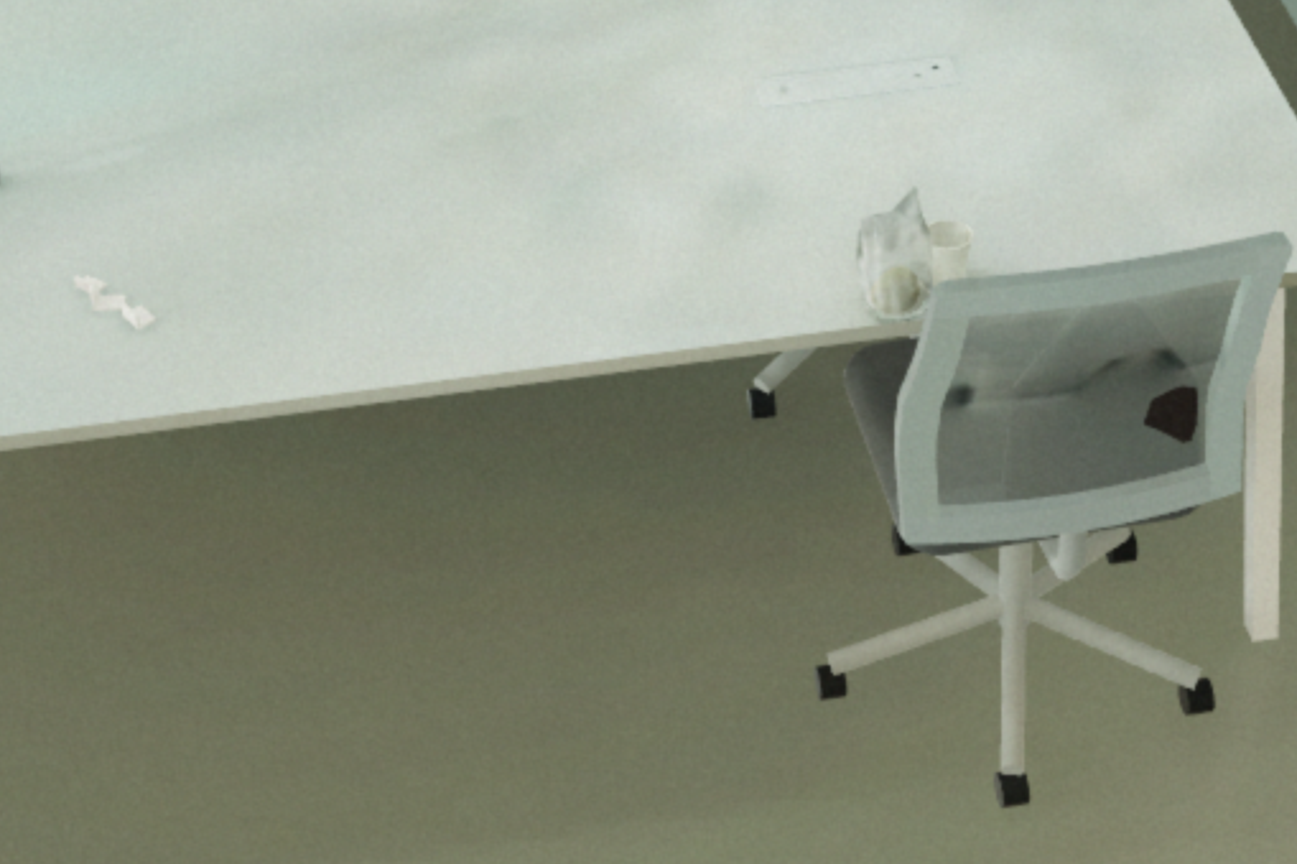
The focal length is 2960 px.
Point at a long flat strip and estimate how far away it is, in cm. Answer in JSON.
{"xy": [865, 77], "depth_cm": 437.0}
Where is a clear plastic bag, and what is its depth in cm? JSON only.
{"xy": [908, 284], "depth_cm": 388.7}
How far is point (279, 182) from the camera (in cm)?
420.5
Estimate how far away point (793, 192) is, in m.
4.148
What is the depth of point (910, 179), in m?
4.164
